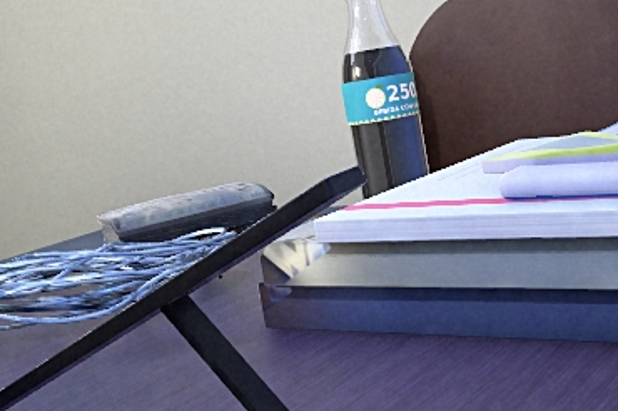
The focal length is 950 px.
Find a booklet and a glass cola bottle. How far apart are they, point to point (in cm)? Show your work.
Booklet: at (475, 194), depth ≈ 47.4 cm
Glass cola bottle: at (376, 126), depth ≈ 69.7 cm
Offset across the image ≈ 7.7 cm
Depth offset = 69.7 − 47.4 = 22.3 cm
Distance = √(offset across the image² + depth offset²) = √(7.7² + 22.3²) = 23.6 cm
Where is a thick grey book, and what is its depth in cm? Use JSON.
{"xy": [610, 256], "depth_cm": 39.9}
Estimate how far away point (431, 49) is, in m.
0.739
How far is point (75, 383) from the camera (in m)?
0.469
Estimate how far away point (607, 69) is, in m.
0.672
